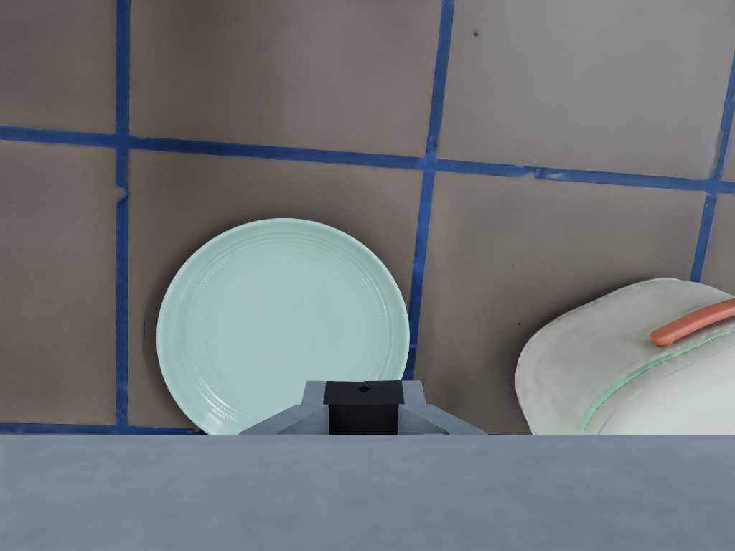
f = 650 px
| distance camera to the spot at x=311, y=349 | 54.1 cm |
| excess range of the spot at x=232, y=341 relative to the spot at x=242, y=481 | 43.2 cm |
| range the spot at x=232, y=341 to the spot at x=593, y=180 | 32.5 cm |
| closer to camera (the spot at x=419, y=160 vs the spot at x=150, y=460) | the spot at x=150, y=460 |
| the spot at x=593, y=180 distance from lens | 54.2 cm |
